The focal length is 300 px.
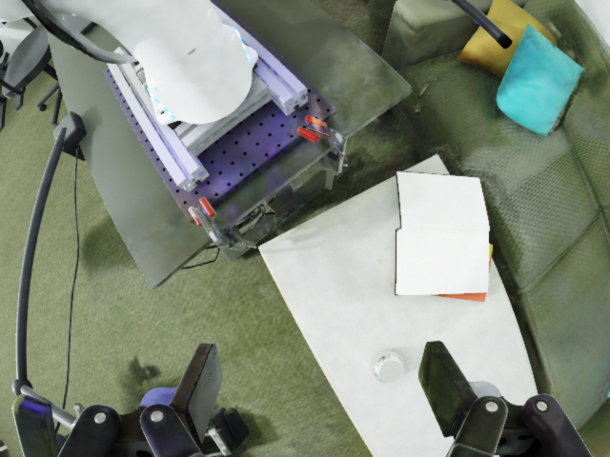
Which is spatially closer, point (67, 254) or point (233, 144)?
point (233, 144)

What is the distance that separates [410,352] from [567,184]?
2.669 ft

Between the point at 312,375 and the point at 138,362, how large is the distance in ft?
2.75

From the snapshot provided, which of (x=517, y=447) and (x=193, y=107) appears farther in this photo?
(x=193, y=107)

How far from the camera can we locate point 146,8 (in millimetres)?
183

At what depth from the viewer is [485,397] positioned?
0.231ft

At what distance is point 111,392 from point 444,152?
1870 millimetres

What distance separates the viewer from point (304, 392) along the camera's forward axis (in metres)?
1.12

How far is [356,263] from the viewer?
28.74 inches

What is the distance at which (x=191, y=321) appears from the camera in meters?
1.18

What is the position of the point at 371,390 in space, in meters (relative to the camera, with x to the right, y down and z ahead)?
(0.176, 0.431, 0.688)

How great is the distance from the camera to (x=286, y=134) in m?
0.46

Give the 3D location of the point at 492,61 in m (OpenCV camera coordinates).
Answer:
(0.622, -0.556, 0.732)

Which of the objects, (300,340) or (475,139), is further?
(300,340)

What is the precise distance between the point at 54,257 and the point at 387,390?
1.78m

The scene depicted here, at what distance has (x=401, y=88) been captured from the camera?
18.68 inches

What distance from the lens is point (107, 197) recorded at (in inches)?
18.85

